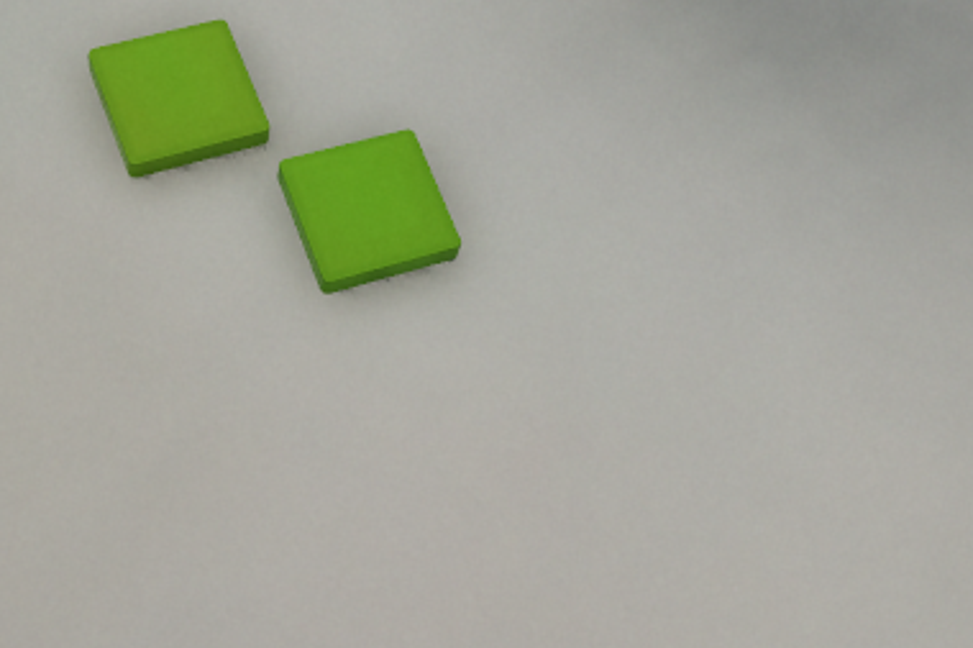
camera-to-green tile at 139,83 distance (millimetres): 310
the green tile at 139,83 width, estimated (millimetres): 26
